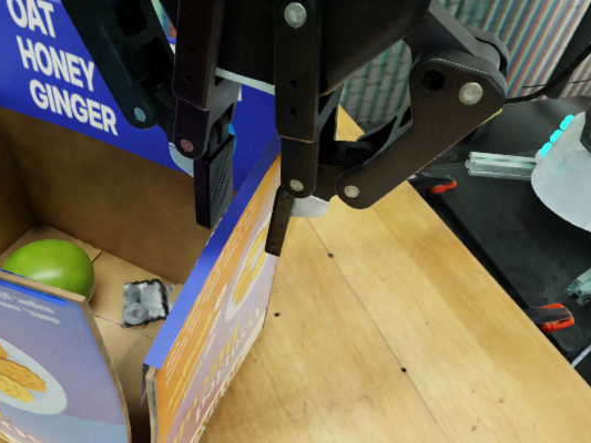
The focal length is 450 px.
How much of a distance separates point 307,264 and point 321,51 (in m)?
0.329

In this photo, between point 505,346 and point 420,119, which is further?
point 505,346

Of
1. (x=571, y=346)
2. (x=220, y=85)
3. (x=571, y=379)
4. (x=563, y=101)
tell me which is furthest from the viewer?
(x=563, y=101)

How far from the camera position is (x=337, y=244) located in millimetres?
460

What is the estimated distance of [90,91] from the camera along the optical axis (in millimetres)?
271

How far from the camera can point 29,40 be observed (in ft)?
0.861

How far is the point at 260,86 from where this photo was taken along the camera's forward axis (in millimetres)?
134

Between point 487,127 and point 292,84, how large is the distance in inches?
29.08

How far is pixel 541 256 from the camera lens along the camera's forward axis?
58.5cm

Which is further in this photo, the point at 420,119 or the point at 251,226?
the point at 251,226

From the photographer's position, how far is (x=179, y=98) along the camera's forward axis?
0.474 feet

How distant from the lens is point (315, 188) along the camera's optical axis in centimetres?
15.7

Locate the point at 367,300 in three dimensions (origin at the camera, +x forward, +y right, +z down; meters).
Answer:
(0.416, 0.066, 0.073)

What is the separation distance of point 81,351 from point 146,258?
258 millimetres

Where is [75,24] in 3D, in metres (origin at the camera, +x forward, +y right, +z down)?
(0.140, -0.068, -0.061)

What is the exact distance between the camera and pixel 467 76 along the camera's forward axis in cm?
10.9

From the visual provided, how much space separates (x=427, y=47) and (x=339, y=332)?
0.307m
